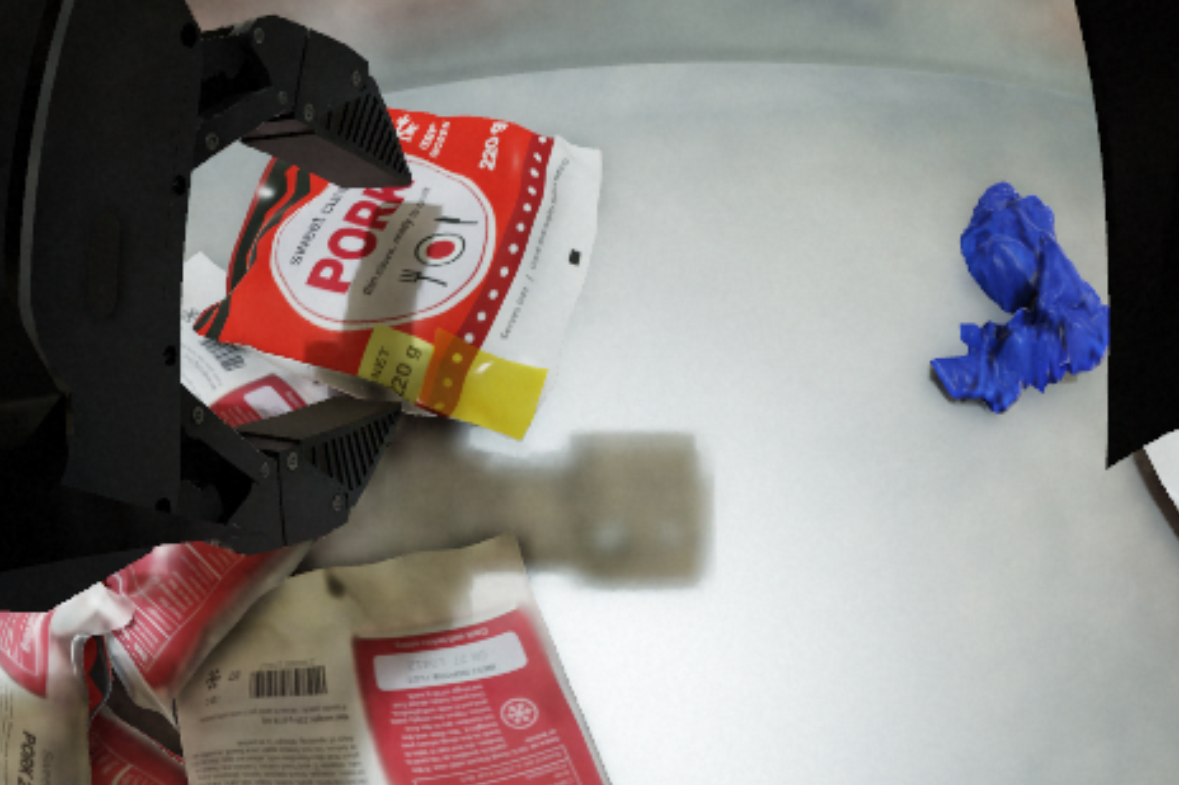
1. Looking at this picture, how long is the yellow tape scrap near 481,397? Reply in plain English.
In the real world, the longest dimension of the yellow tape scrap near 481,397 is about 41 millimetres.
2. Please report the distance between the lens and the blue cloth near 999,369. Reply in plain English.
The z-distance from the camera to the blue cloth near 999,369 is 204 millimetres.
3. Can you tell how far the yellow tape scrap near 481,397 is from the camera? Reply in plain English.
Measured from the camera, the yellow tape scrap near 481,397 is 205 millimetres away.
